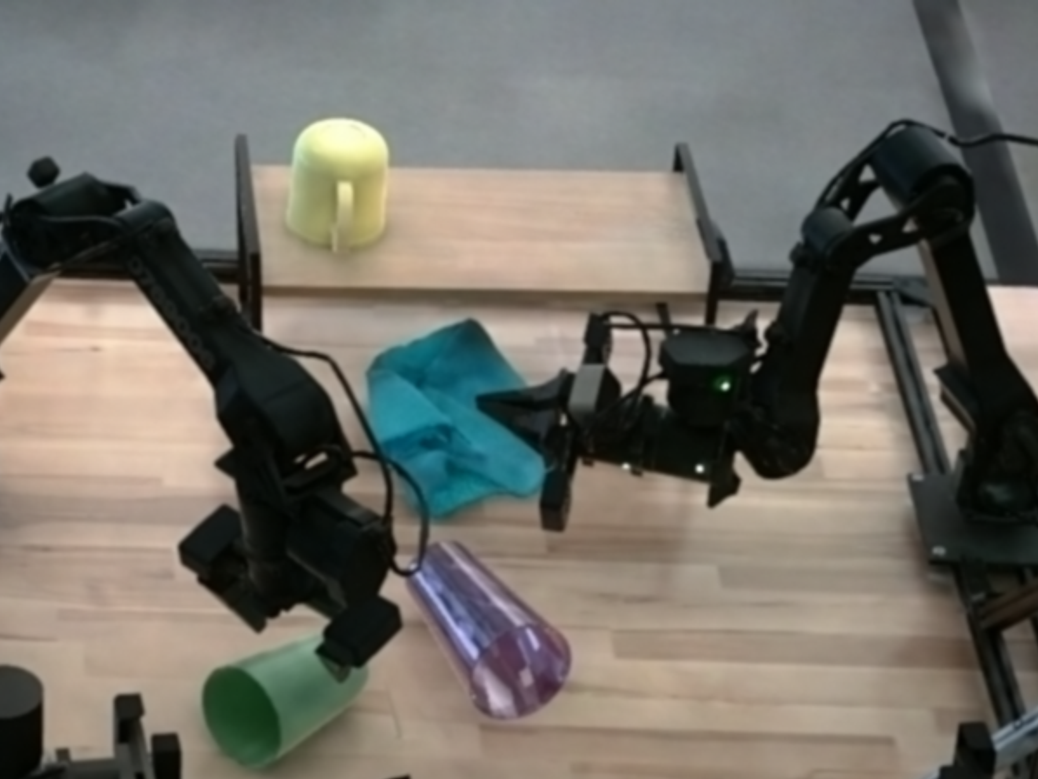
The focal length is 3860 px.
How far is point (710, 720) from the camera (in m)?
3.10
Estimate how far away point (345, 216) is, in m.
3.30
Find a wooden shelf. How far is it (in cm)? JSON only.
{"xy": [517, 235], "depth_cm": 339.0}
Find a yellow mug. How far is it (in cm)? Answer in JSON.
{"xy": [345, 157], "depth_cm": 331.3}
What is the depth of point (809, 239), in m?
3.05
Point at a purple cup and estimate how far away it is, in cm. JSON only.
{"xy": [472, 621], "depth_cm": 306.5}
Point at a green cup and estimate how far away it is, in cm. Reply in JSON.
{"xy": [268, 715], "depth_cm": 306.3}
